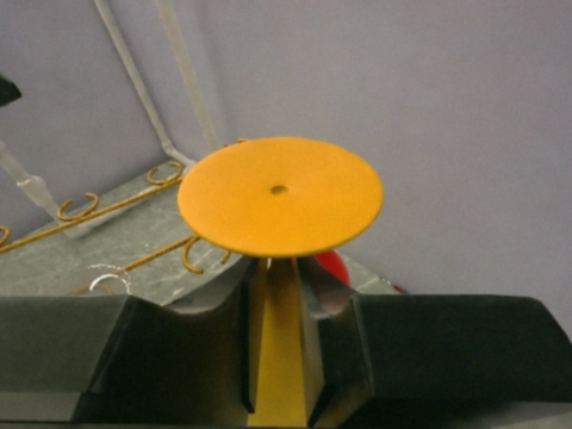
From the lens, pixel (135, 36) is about 783 millimeters away.
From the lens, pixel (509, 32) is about 242 millimeters away.
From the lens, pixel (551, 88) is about 243 millimeters away.
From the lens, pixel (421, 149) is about 354 millimeters away.
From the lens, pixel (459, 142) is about 318 millimeters away.
